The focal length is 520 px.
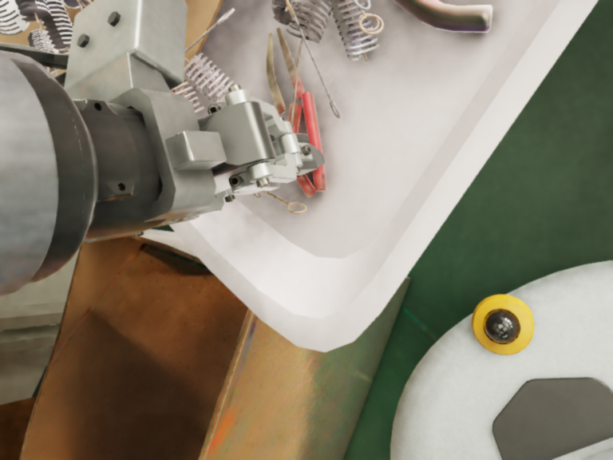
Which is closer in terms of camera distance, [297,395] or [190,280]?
[297,395]

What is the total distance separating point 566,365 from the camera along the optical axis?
57.4 cm

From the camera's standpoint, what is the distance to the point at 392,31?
0.31m

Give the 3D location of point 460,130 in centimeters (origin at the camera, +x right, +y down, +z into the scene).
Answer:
(8.0, -5.2, 26.9)

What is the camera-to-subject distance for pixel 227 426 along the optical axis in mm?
605

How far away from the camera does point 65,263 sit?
0.16 m

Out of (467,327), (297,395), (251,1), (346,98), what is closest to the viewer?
(346,98)

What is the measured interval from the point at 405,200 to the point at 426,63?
0.259 ft

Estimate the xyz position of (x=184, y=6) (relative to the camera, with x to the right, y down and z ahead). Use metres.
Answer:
(-0.053, -0.097, 0.225)

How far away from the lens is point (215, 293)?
965 millimetres

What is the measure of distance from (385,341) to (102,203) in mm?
853

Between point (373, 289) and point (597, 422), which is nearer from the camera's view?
point (373, 289)

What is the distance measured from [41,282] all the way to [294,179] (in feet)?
4.26

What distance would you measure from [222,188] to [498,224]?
73.6 centimetres

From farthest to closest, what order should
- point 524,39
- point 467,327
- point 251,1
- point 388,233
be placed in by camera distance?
point 467,327, point 251,1, point 388,233, point 524,39

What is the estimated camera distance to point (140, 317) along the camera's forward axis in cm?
83.4

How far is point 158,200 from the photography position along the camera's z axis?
0.18m

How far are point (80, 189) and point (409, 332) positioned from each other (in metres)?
0.87

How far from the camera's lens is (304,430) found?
0.80 m

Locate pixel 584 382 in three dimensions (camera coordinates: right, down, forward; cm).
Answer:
(30.1, 16.5, 56.0)

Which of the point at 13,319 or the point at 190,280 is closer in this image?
the point at 190,280

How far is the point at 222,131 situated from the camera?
19.9 cm

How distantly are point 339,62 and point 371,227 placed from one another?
10.6cm
